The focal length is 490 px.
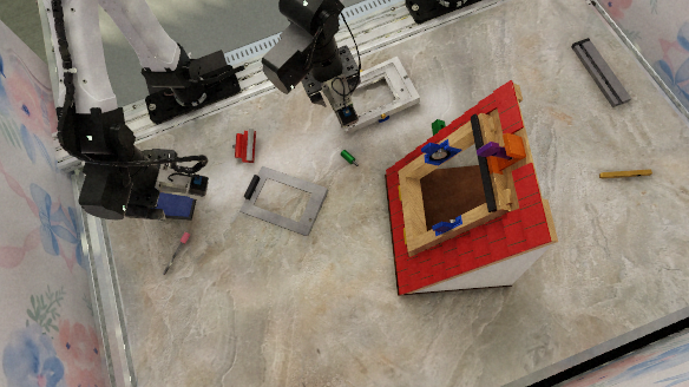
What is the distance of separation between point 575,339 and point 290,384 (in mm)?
467

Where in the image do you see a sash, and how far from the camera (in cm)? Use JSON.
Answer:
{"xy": [399, 85], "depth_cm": 98.3}

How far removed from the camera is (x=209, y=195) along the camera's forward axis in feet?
3.132

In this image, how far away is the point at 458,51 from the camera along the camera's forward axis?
1.032 m

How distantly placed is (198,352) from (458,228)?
1.604ft

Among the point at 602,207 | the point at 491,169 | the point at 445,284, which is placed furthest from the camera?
the point at 602,207

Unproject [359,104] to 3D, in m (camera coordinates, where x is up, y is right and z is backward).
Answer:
(0.183, 0.030, -1.003)

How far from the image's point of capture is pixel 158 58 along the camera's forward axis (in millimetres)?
860

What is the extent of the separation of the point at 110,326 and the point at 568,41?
1.067 m

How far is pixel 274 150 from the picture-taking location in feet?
3.215

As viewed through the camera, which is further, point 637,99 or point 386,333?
point 637,99

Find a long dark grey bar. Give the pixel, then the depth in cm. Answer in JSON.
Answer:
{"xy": [604, 72], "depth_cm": 96.5}

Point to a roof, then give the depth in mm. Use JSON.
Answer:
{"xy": [502, 247], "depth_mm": 648}

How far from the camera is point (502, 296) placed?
0.829m

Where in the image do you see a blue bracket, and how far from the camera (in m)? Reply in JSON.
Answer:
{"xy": [437, 151], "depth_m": 0.775}

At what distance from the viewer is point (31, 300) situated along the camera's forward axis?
76.1 cm

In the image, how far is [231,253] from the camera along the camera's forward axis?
90.4cm

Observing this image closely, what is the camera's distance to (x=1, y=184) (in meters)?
0.803

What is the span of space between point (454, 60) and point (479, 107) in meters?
0.340

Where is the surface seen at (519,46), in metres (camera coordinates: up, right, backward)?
(0.306, 0.364, -1.022)
